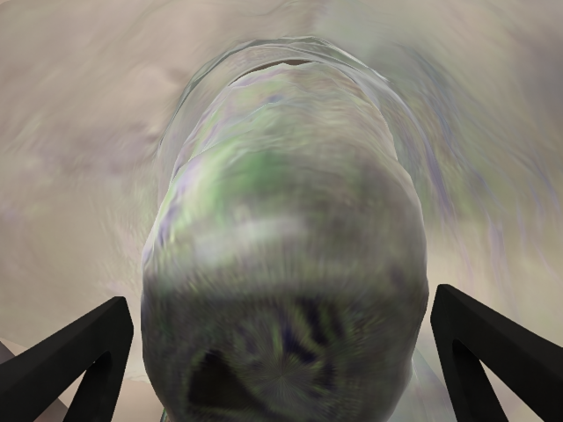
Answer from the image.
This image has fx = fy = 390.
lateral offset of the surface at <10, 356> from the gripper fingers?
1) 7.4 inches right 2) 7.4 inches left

2)

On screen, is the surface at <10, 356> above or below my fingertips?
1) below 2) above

1)

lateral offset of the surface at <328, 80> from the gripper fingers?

0.6 inches right

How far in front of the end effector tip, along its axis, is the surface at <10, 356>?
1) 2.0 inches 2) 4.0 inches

2)

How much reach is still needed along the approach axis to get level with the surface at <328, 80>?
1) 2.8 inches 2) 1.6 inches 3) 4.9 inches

2)

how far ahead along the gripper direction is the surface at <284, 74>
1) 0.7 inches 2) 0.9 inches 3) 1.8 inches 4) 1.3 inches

3)

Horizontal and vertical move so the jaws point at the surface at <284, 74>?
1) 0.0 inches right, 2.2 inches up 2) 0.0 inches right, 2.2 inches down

1)

